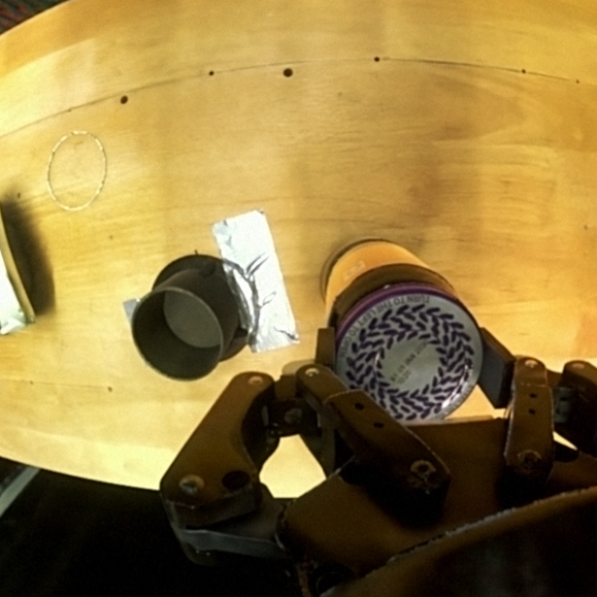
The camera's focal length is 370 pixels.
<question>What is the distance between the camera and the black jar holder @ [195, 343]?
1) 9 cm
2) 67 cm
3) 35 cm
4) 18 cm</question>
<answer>3</answer>
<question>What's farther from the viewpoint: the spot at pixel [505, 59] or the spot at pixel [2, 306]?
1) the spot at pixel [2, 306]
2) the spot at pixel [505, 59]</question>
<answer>1</answer>
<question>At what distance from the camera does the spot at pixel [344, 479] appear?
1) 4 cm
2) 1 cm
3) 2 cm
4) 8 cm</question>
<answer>4</answer>
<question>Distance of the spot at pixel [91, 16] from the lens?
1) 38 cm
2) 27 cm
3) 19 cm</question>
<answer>2</answer>
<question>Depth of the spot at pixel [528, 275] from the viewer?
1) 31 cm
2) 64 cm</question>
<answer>1</answer>
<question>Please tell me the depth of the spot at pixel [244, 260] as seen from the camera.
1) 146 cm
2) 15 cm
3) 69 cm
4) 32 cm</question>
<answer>4</answer>
